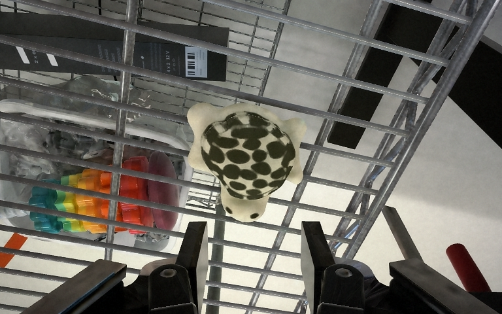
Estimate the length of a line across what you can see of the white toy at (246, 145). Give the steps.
True size ~ 6.1 cm
Endpoints: (246, 103), (246, 222)
Size in the image = 222 - 103 = 119 px
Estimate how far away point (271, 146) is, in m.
0.185
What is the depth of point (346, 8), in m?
0.862
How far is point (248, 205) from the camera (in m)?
0.202
